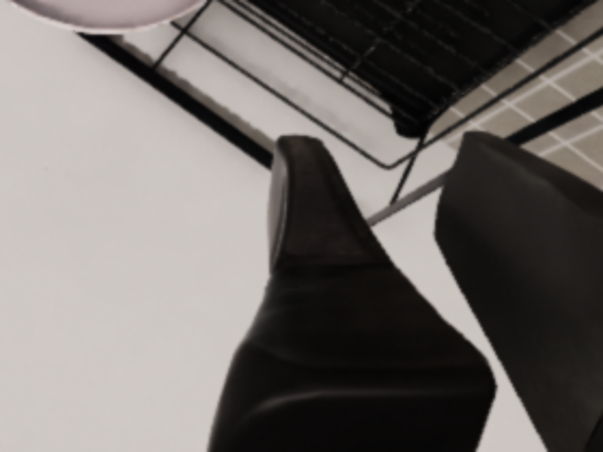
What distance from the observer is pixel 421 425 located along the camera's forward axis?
0.194 feet

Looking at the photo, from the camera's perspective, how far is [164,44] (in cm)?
51.0

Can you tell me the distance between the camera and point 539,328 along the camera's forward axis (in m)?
0.113

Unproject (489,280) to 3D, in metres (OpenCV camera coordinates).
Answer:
(0.029, 0.008, 0.123)

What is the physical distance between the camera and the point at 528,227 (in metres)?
0.113

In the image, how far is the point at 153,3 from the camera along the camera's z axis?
0.379 meters

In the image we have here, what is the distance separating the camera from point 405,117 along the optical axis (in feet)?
1.790

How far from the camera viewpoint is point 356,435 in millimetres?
59

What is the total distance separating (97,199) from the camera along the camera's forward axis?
0.463 metres

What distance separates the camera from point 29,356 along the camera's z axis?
42.3cm

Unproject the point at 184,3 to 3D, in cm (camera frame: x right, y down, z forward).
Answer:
(-7.2, -13.4, 38.5)
